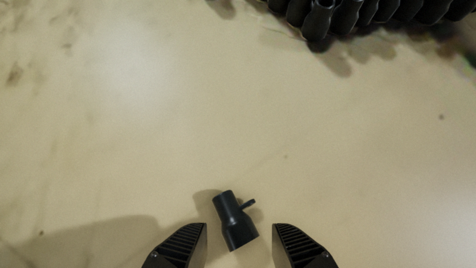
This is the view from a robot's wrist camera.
What's the sideways correction so the jaws line up with the black stepped cylinder at pixel 233,231? (in cm)
left 0.5 cm
How far should you strafe to line up with point 439,17? (in cm)
right 20.9 cm
For alignment with point 318,3, what lateral step should the arm take? (in cm)
right 7.1 cm
